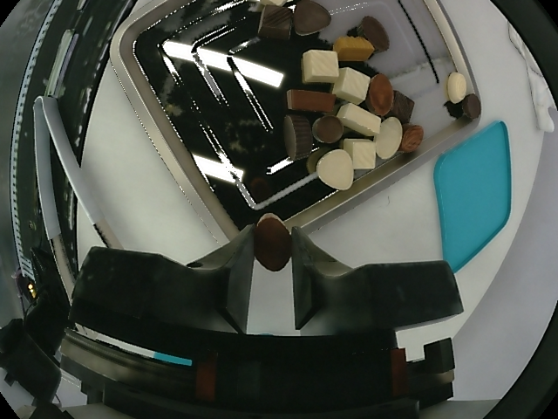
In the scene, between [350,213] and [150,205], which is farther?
[350,213]

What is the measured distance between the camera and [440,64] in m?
0.176

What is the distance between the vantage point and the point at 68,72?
0.418 feet

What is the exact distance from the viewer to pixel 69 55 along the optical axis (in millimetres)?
121

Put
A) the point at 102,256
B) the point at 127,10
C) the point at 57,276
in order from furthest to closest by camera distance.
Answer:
the point at 57,276, the point at 127,10, the point at 102,256

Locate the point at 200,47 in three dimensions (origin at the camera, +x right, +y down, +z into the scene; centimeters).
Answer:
(-6.5, -13.5, 15.1)

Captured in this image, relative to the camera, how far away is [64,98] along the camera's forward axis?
13.6 cm

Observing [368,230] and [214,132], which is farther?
[368,230]

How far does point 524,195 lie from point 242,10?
1.828ft

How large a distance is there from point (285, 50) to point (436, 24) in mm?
197

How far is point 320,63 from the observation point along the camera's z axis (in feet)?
0.504

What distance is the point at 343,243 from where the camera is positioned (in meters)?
0.227

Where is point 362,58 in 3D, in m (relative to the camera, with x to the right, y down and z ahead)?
(0.073, -0.133, 0.162)

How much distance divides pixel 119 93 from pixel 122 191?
91mm

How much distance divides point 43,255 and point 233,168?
0.269m

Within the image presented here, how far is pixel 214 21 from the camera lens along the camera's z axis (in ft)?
0.469

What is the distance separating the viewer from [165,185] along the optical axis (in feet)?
0.605
